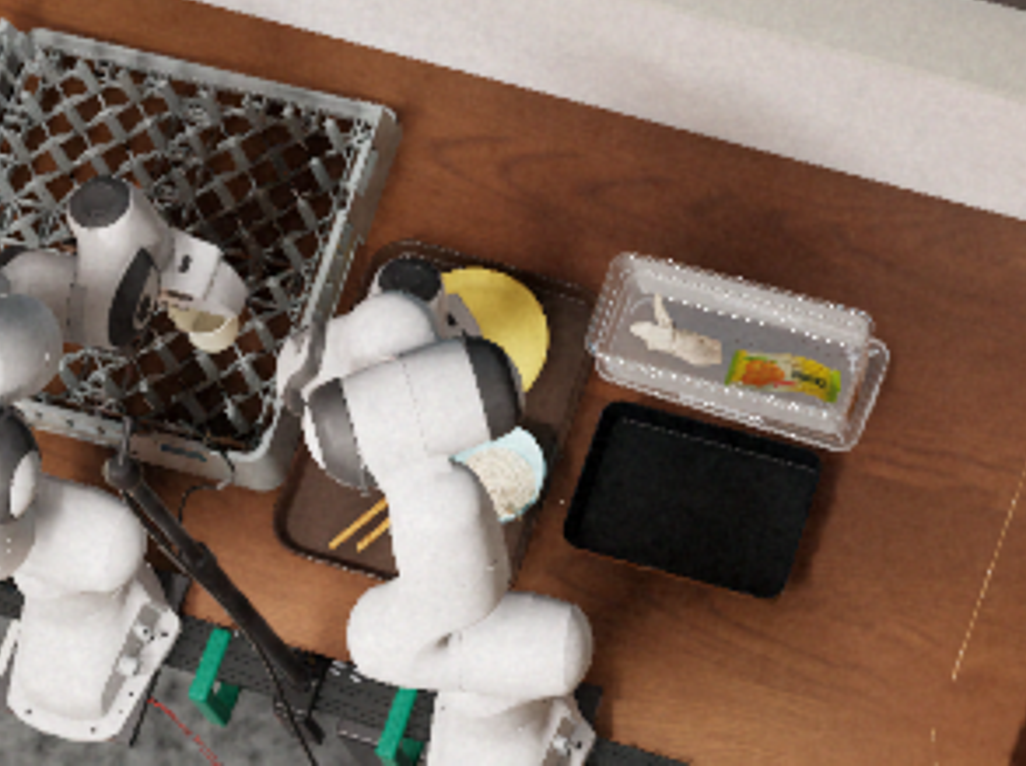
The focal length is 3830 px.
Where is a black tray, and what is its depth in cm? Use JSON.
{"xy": [719, 515], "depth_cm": 441.9}
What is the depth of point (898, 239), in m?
4.54
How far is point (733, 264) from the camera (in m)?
4.54
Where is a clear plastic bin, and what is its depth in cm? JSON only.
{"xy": [709, 295], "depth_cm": 447.9}
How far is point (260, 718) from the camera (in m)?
5.15
